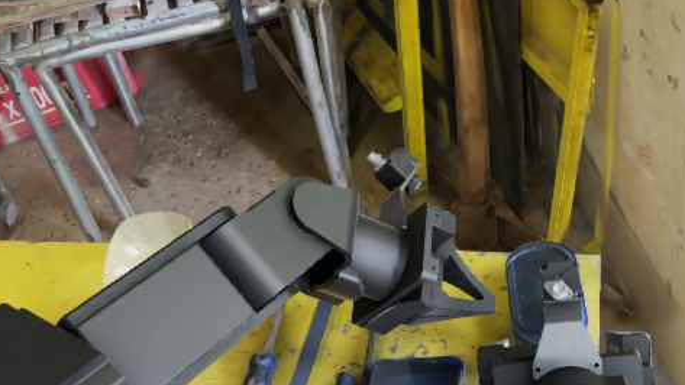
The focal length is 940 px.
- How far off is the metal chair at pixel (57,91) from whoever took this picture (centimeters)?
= 137.9
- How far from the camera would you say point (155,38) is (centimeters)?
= 134.6
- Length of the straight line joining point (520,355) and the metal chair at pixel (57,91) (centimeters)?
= 93.0
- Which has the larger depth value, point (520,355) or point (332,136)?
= point (332,136)
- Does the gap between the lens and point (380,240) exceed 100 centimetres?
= No.
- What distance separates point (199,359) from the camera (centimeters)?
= 57.8
